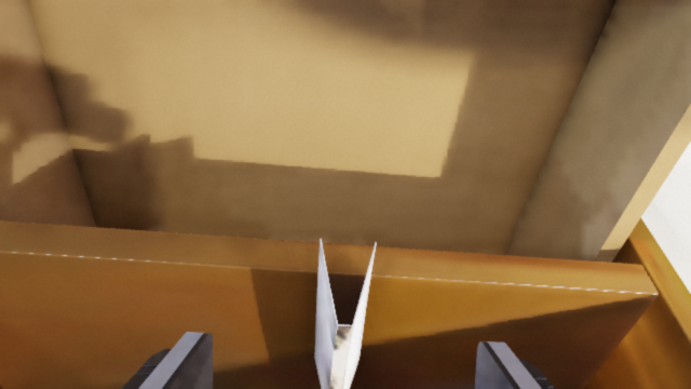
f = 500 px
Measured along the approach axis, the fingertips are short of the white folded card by 4.3cm.
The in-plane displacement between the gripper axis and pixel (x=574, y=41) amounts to 12.8cm right and 12.1cm up.
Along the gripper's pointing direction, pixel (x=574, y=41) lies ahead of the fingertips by 14.4cm.
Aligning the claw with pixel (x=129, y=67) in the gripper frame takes 12.6cm left and 10.9cm up.
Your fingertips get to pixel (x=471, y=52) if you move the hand 7.1cm right, 11.6cm up and 14.8cm forward.
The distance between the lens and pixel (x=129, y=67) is 29.2cm.
